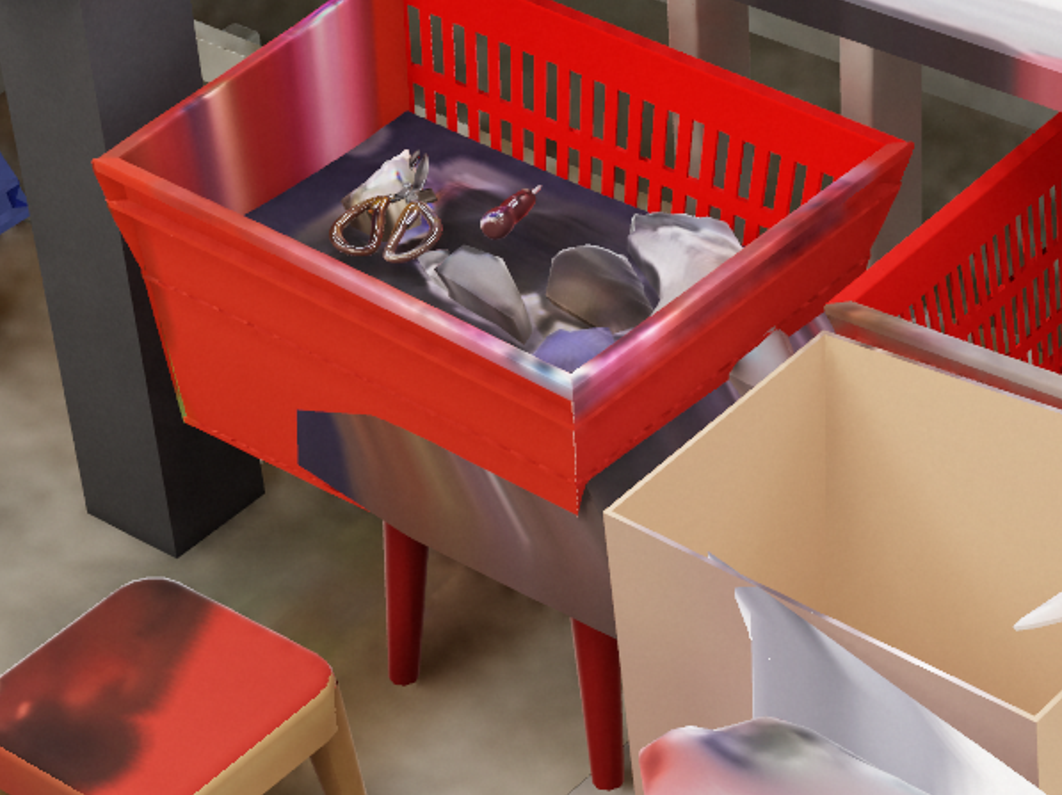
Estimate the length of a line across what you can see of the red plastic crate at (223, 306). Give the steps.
Real span ≈ 62.5 cm
Opposite edges: (140, 129), (735, 364)
Span in the image = sqrt((735 - 140)^2 + (364 - 129)^2) = 640 px
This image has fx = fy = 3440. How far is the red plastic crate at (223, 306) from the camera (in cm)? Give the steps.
Distance from the camera = focal length * real span / span in the image = 3440 * 62.5 / 640 = 335.9 cm
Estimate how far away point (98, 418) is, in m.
3.682
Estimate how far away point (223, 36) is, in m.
4.207
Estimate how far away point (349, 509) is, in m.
3.766
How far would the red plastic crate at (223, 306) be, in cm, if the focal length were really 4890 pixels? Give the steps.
Distance from the camera = focal length * real span / span in the image = 4890 * 62.5 / 640 = 477.5 cm
